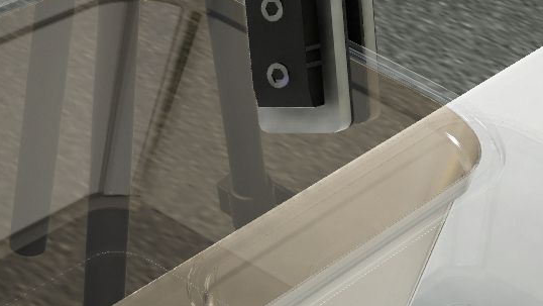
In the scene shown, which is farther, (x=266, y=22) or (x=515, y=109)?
(x=515, y=109)

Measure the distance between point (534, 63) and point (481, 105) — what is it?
0.053 metres

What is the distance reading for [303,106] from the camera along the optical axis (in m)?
0.441

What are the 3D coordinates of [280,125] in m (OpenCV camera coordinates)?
(0.002, -0.006, 0.451)

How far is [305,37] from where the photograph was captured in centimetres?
43.6

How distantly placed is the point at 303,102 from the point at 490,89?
388 mm

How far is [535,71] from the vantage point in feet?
2.758

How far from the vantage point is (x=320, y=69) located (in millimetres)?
442

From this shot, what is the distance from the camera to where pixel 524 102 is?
2.671ft

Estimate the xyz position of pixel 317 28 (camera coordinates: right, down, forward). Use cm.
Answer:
(1.0, -2.8, 44.1)

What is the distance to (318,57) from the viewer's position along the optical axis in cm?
44.1

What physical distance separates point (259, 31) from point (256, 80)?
11 mm

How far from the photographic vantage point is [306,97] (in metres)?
0.439

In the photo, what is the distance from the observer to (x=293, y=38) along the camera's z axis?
17.23 inches

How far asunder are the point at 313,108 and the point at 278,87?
0.010m

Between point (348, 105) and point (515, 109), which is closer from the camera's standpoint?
point (348, 105)

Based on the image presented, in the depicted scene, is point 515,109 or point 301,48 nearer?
point 301,48

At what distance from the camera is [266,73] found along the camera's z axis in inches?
17.40

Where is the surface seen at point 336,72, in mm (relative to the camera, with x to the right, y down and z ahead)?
(15, -18, 441)
